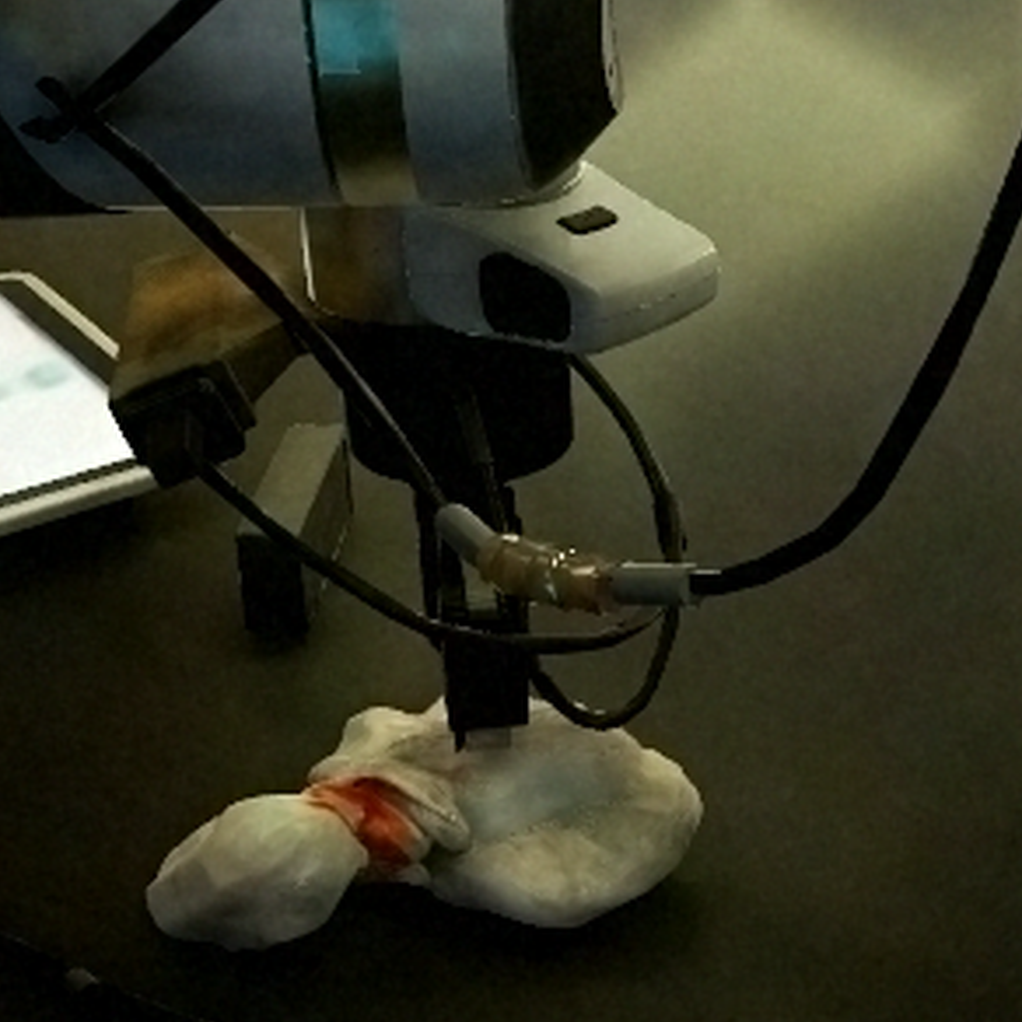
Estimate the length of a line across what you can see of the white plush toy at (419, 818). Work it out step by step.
Actual span ≈ 17.8 cm
Edges: (189, 836), (699, 797)
Span in the image = √((699 - 189)² + (836 - 797)²) = 511 px
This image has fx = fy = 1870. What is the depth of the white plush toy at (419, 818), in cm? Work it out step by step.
Distance = focal length × actual span / span in the image = 1870 × 17.8 / 511 = 65.1 cm
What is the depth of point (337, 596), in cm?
88.6
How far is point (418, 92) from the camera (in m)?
0.444
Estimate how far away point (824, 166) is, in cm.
155.2
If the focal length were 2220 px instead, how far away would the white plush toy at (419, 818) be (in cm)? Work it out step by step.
Distance = focal length × actual span / span in the image = 2220 × 17.8 / 511 = 77.3 cm
